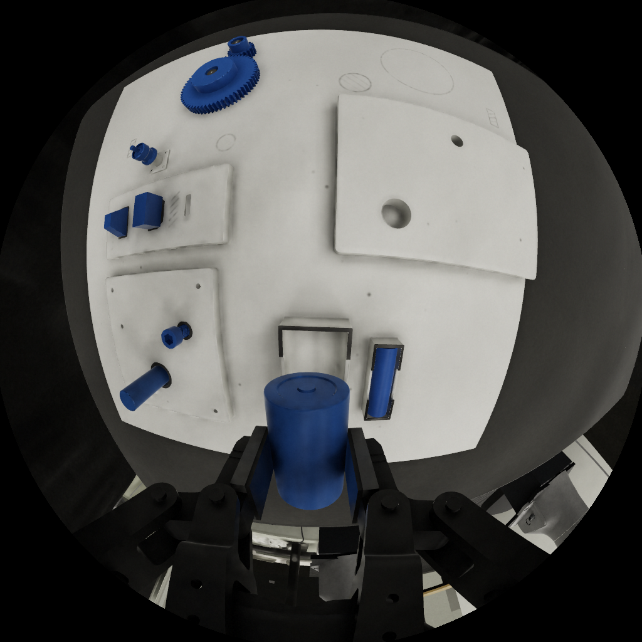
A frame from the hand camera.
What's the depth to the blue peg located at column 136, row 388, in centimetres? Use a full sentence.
From the viewpoint of this photo, the blue peg located at column 136, row 388 is 10.7 centimetres away.
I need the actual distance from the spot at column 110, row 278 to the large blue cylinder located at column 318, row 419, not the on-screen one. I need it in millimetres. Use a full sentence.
Measured in 3D, the distance from the spot at column 110, row 278 to the large blue cylinder located at column 318, row 419 is 185 millimetres.
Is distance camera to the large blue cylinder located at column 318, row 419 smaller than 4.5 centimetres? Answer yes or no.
No.
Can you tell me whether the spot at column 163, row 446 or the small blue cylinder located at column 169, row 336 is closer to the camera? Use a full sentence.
The spot at column 163, row 446 and the small blue cylinder located at column 169, row 336 differ in depth, and the closer of them is the small blue cylinder located at column 169, row 336.
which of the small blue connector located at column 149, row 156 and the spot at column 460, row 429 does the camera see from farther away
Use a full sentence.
Ranking the small blue connector located at column 149, row 156 and the spot at column 460, row 429 by depth, the farther comes out as the spot at column 460, row 429.
